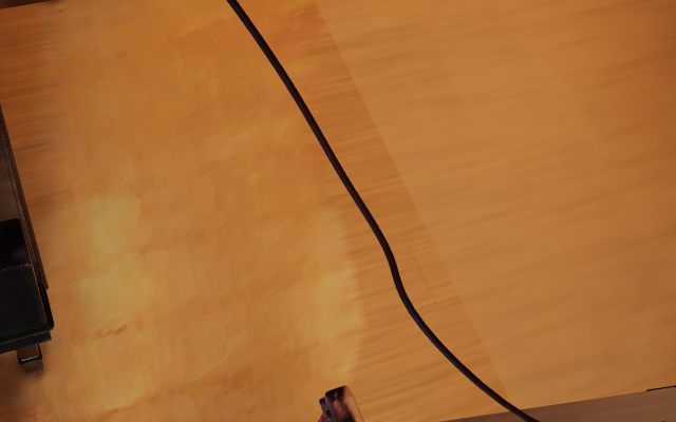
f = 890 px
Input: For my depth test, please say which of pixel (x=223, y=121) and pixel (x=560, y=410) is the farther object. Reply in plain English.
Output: Pixel (x=223, y=121) is more distant.
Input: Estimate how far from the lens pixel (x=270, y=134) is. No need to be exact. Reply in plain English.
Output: Close to 1.8m.
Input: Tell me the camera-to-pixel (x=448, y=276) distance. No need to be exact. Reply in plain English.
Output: 1.7m, roughly.
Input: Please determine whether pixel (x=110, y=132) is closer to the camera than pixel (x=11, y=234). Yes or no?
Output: No.
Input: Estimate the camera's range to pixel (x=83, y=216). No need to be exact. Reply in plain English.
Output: I'd say 1.6m.
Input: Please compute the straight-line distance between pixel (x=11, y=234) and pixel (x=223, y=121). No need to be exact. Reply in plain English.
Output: About 1.1m.
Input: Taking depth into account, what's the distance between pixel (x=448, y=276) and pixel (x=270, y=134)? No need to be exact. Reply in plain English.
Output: Straight line: 0.5m.
